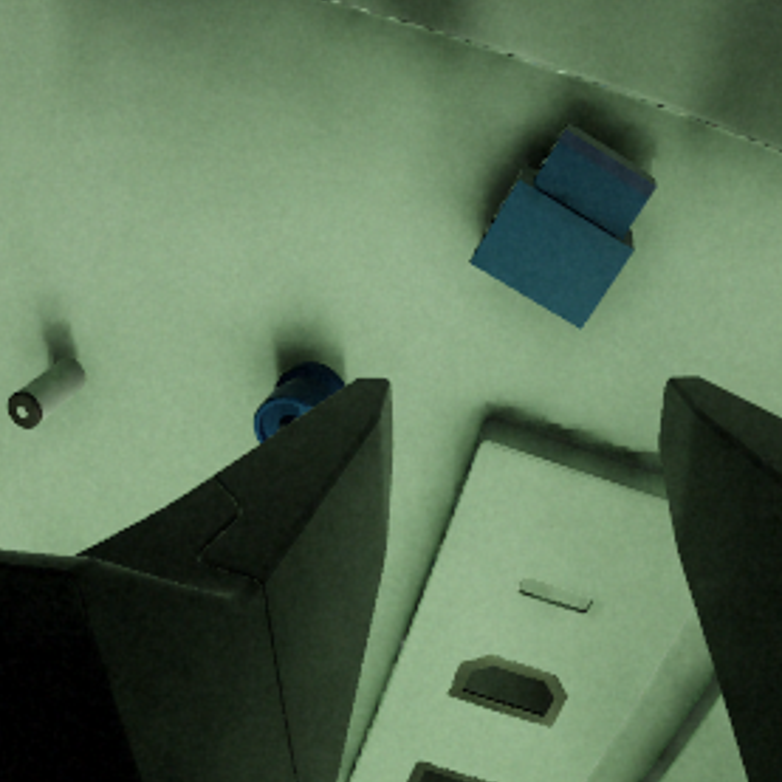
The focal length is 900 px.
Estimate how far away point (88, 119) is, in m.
0.159
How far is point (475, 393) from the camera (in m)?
0.162
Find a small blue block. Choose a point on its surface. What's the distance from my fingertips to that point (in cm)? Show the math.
Where the fingertips would meet: pixel (527, 420), depth ~ 10.8 cm
Small blue block: pixel (588, 196), depth ~ 13.6 cm
Ahead = object depth - fingertip depth = 13.6 - 10.8 = 2.8 cm
Right of the fingertips ~ 1.2 cm
Down from the fingertips ~ -3.0 cm
Distance = sqrt(ahead**2 + right**2 + down**2) = sqrt(2.8**2 + 1.2**2 + (-3.0)**2) = 4.3 cm
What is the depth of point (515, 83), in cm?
14.3
